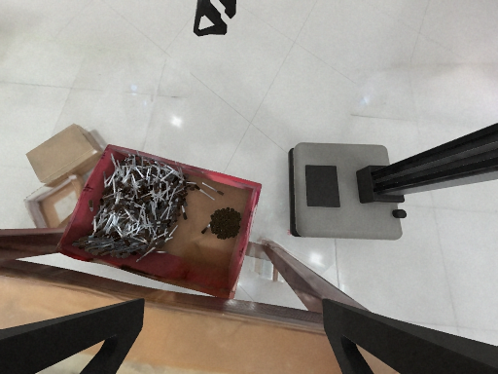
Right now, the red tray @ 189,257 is 0.288 m from the gripper tips.
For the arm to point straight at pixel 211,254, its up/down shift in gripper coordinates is 0.055 m down.
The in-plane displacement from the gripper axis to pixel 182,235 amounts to 0.140 m left and 0.015 m down.
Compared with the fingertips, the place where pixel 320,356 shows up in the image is lower.
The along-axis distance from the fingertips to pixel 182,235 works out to 0.258 m.
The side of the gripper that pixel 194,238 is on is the left.
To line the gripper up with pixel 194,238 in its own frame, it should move 0.113 m left and 0.021 m down.
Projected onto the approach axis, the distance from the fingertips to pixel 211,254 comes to 0.254 m.
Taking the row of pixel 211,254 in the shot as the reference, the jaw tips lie below it.
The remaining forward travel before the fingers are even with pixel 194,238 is 0.257 m.
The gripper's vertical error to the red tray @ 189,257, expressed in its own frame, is 0.061 m down.
